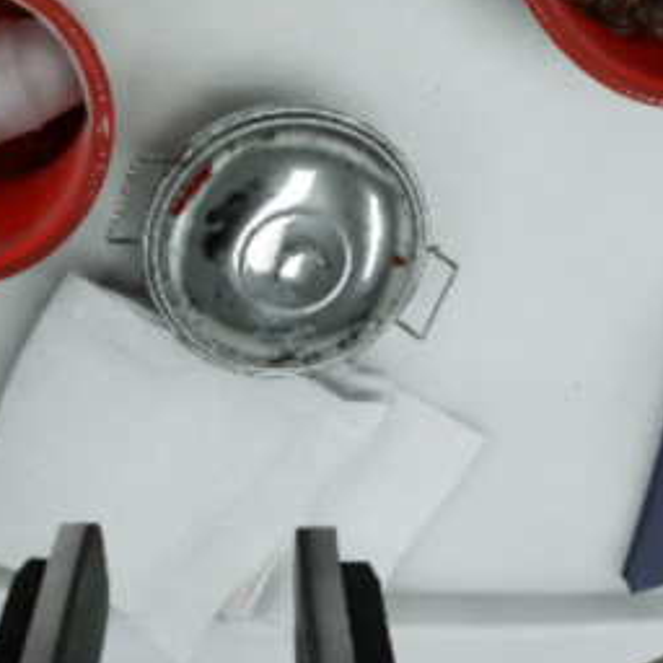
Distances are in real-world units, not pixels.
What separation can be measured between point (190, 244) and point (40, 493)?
13.1cm

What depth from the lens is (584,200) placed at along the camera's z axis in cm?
34.6

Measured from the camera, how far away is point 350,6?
0.937ft

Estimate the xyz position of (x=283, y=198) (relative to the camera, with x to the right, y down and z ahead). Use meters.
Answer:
(-0.015, -0.043, 0.264)

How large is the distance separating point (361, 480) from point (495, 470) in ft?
0.229

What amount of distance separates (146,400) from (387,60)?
0.157 m

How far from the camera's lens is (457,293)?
352mm

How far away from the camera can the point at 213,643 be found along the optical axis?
428 mm

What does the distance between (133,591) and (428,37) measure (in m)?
0.264

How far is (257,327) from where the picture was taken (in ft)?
0.931

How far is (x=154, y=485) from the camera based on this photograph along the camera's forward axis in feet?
1.094

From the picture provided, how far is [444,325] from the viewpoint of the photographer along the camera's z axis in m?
0.357

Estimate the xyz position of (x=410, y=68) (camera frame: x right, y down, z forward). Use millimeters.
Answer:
(31, -98, 302)

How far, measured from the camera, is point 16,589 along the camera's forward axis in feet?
0.421

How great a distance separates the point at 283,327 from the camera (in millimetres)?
286

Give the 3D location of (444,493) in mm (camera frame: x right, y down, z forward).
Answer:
(55, 78, 397)
